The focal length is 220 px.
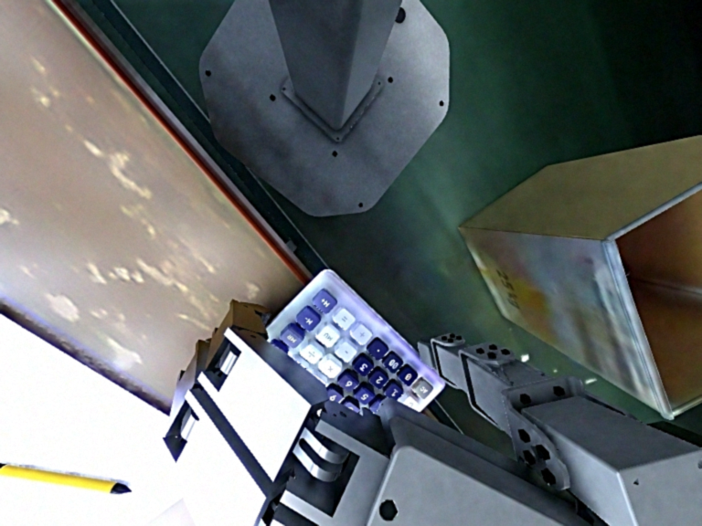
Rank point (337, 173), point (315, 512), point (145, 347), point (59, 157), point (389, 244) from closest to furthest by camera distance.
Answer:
1. point (315, 512)
2. point (59, 157)
3. point (145, 347)
4. point (337, 173)
5. point (389, 244)

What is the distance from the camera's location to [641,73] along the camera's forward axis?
1.006 meters

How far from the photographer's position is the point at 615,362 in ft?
2.243

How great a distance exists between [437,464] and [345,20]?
1.154 feet

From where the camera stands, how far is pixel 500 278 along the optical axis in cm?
101.5

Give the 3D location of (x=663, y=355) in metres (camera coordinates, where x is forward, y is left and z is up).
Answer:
(0.741, -1.041, -0.309)

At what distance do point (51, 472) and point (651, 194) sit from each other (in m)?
1.098

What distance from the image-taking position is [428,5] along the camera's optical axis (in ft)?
2.821

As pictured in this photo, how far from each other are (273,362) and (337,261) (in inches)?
38.44

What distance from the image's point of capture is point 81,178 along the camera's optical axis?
0.149 metres

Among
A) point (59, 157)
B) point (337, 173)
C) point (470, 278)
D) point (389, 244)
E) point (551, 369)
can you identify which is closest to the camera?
point (59, 157)

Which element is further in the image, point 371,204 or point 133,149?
point 371,204

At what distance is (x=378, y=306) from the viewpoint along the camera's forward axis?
3.755 ft

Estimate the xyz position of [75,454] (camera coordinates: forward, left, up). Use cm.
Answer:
(19.2, 23.8, -16.6)

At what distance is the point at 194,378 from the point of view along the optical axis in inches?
4.26

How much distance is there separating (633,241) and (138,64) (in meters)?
2.046

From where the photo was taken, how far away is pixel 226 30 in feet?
1.602

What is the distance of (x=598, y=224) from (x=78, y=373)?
36.45 inches

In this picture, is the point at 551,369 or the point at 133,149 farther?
the point at 551,369

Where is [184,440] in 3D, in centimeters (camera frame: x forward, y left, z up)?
(9.8, 7.4, -7.9)

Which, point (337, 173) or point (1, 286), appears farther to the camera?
point (337, 173)

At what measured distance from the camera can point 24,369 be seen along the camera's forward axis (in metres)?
0.170

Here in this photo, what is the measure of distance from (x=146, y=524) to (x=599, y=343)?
1097mm
